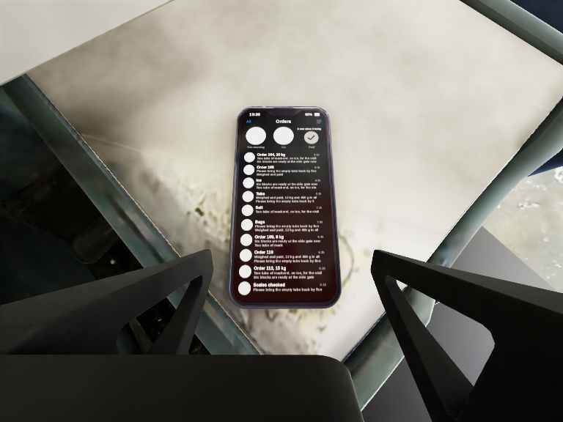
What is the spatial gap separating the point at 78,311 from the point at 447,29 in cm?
32.0

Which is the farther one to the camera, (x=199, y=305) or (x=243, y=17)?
(x=243, y=17)

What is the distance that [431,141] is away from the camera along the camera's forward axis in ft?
0.548

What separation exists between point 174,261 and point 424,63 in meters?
0.256

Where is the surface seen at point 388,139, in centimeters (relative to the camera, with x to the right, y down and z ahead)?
(8.8, -5.9, 16.7)

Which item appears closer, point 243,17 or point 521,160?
point 521,160

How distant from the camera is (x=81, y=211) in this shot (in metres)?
0.601

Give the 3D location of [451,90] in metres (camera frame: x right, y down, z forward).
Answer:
(0.149, -0.106, 0.179)

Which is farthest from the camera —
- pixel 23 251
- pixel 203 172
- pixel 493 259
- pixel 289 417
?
pixel 23 251

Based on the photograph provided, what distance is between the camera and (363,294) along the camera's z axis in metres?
0.139

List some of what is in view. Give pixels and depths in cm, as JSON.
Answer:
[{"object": "teal plastic crate", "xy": [43, 111], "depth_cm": 16.2}, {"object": "black smartphone", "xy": [295, 225], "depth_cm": 13.9}]

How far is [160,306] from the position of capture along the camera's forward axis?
0.539 metres

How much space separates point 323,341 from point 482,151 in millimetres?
193

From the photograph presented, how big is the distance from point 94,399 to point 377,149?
18.8cm

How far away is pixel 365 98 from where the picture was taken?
17.7cm

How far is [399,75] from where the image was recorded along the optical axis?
183 mm

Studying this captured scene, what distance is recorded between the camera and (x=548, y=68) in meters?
0.185

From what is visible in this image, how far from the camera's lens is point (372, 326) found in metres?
0.134
